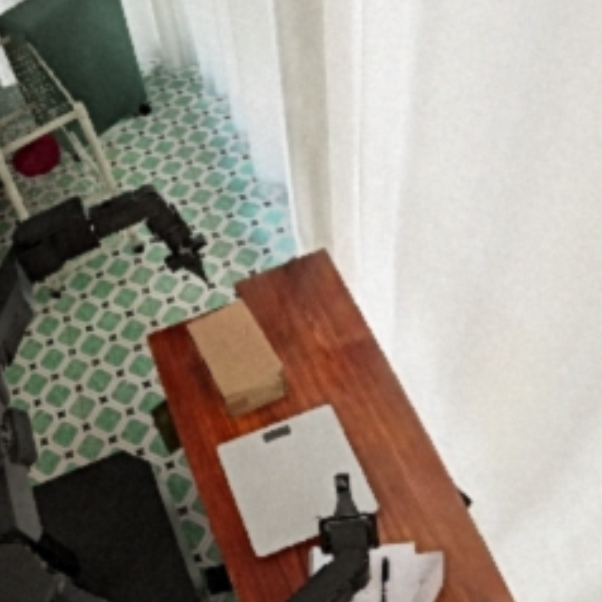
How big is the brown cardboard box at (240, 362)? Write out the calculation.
True size ≈ 23.3 cm
Opposite edges: (214, 311), (263, 404)
Size in the image = sqrt((263 - 214)^2 + (404 - 311)^2) = 105 px
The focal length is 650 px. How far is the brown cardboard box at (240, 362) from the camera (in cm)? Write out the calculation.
Distance = focal length * true size / size in the image = 650 * 23.3 / 105 = 144.2 cm
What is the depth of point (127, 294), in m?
2.260
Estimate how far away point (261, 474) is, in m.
1.349
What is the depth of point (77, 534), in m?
1.590
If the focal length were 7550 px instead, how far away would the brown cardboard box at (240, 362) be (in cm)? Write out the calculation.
Distance = focal length * true size / size in the image = 7550 * 23.3 / 105 = 1675.4 cm
